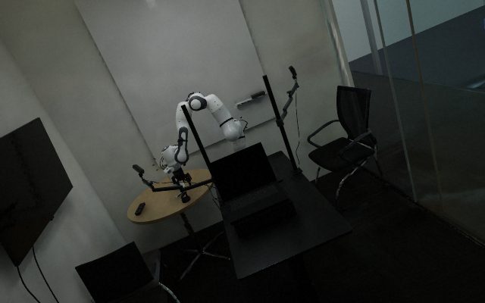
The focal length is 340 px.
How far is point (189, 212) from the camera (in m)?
3.346
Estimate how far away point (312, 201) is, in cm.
192.4
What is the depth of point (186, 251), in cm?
314.0
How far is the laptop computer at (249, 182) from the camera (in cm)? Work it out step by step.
Actual size ≈ 34.8 cm
Endpoints: (221, 194), (273, 172)
Apparent size = sqrt((273 - 221)^2 + (194 - 172)^2) = 56 px
Distance = focal length * actual size / apparent size = 340 * 34.8 / 56 = 211.3 cm
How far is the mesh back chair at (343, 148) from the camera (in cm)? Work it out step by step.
Actual size ≈ 60.3 cm
Endpoints: (308, 155), (376, 142)
Apparent size = sqrt((376 - 308)^2 + (155 - 142)^2) = 69 px
Distance = focal length * actual size / apparent size = 340 * 60.3 / 69 = 297.1 cm
